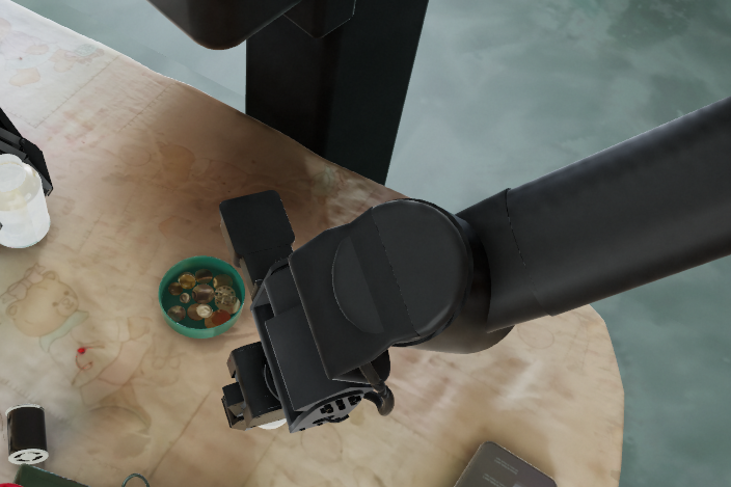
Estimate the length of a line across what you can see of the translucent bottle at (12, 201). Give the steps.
Real size ~ 9.9 cm
Edge pixels: (1, 154), (24, 247)
Size in the image = sqrt((24 - 1)**2 + (247 - 154)**2) = 96 px
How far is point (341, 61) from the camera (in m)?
1.00
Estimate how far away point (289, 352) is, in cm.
54.0
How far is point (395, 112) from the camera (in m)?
1.20
